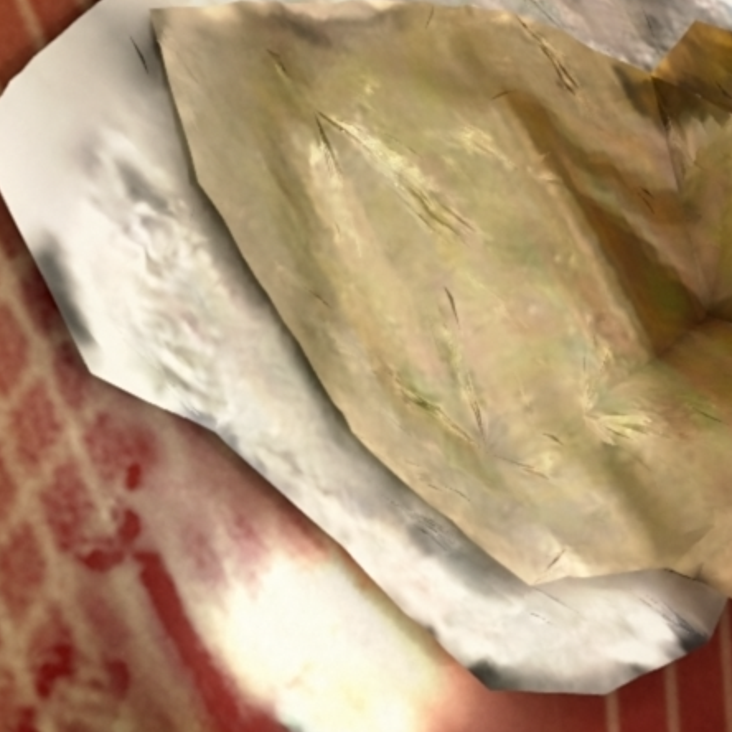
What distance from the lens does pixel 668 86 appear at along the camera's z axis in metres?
0.482

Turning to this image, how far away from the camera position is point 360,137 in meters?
0.438

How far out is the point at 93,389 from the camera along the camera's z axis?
1.354 ft

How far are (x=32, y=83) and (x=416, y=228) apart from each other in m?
0.090

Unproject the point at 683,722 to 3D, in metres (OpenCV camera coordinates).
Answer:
(0.075, 0.084, 0.462)

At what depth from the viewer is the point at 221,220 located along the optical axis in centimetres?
42.0

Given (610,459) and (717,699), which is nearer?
(610,459)

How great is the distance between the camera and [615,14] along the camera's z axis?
50.1cm

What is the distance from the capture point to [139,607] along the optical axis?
405 millimetres

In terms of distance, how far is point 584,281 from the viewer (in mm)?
453

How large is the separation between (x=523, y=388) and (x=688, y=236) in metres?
0.067

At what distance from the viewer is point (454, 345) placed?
439mm

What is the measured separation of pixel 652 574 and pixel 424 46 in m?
0.132

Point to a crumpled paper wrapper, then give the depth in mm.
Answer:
(645, 347), 458 mm

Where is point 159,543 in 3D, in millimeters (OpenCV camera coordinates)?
(-43, 37, 411)

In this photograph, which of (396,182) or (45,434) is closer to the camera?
(45,434)

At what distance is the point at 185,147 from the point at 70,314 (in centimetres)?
5.0
